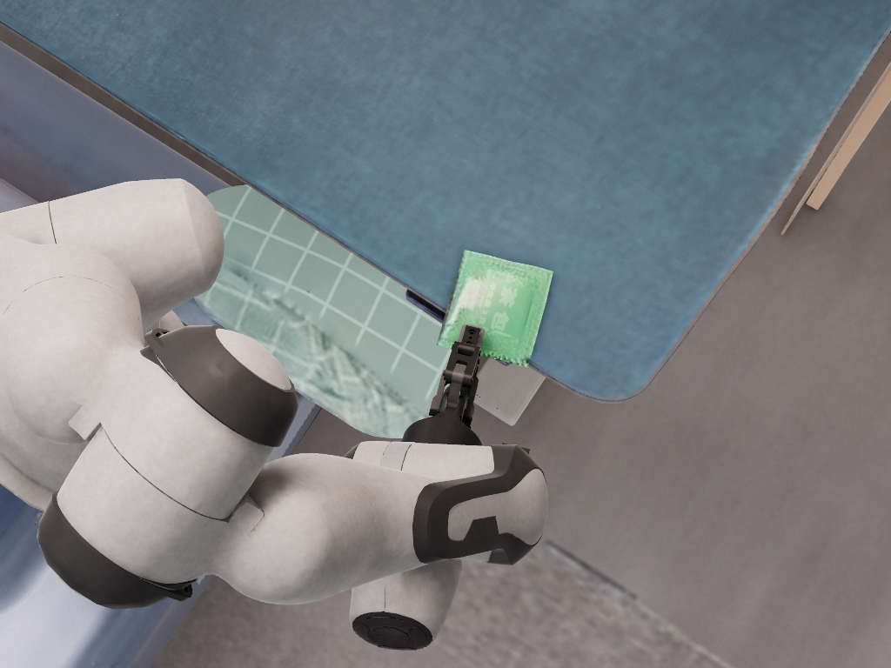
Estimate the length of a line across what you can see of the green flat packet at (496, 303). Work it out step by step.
True size ~ 9.5 cm
Edge pixels: (483, 355), (507, 260)
Size in pixels = sqrt((507 - 483)**2 + (355 - 260)**2) = 98 px
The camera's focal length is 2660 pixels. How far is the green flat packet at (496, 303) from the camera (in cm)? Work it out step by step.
Distance = focal length * true size / size in pixels = 2660 * 9.5 / 98 = 257.9 cm
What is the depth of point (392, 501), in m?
2.01
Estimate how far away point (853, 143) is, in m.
2.99
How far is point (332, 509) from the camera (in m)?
1.91
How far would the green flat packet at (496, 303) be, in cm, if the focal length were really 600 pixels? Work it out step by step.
Distance = focal length * true size / size in pixels = 600 * 9.5 / 98 = 58.2 cm
